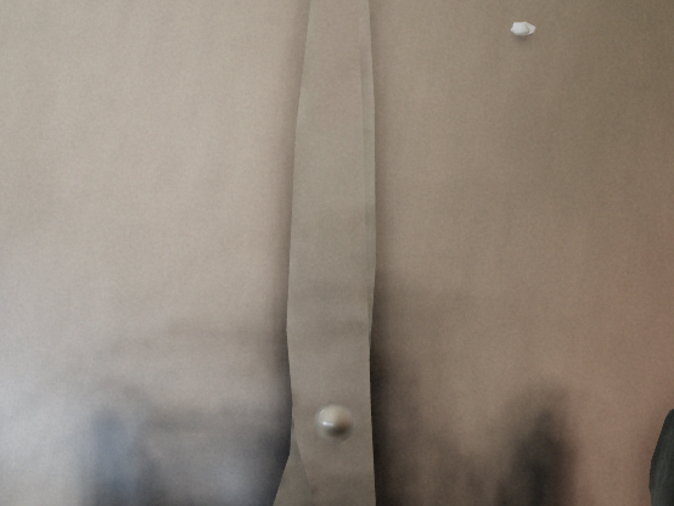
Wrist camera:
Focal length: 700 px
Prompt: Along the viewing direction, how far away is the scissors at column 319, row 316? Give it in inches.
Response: 5.0 in

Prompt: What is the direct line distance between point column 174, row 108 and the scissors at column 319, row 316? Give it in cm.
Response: 5.0 cm

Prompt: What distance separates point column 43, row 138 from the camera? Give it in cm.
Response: 13.6 cm

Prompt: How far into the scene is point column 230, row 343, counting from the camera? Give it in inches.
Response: 5.1 in

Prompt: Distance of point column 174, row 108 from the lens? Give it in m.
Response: 0.137 m

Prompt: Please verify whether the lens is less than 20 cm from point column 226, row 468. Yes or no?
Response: yes

